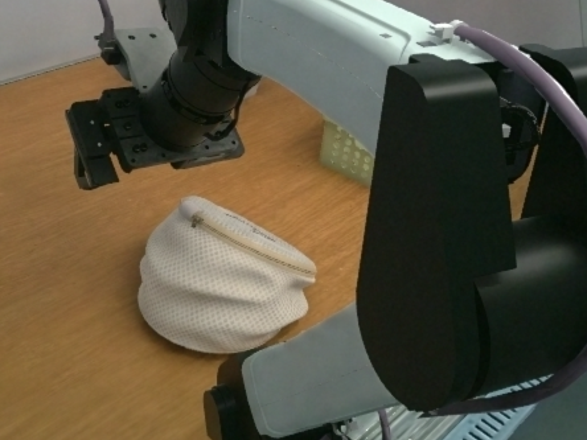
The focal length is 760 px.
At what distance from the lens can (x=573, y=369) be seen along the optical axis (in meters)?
0.292

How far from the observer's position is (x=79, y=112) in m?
0.569

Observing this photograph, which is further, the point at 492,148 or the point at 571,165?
the point at 571,165

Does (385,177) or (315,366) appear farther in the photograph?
(315,366)

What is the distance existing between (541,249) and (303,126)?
2.802ft

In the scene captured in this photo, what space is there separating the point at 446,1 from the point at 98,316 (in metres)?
0.905

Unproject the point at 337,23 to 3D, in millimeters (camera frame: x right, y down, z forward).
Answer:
(20, -88, 341)

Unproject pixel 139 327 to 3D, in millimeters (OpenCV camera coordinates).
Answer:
(-153, 107, 754)

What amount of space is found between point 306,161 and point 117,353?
0.428 metres

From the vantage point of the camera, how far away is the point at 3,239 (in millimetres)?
828

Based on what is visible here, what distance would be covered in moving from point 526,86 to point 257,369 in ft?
0.847

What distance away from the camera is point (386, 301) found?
293 mm

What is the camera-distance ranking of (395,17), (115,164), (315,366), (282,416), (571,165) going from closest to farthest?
(571,165) → (395,17) → (315,366) → (282,416) → (115,164)

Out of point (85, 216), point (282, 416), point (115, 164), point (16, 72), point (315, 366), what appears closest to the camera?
point (315, 366)

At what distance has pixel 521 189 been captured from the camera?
1.067 meters

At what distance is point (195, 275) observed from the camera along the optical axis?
0.713 meters

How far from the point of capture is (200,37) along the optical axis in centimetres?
45.3

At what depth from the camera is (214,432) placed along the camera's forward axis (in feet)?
1.695

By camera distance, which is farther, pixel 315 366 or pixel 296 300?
pixel 296 300

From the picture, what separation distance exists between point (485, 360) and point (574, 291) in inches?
1.71

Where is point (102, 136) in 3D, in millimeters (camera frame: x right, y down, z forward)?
(-145, -63, 572)

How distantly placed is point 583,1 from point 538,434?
49.4 cm

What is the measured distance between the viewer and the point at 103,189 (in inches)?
36.62
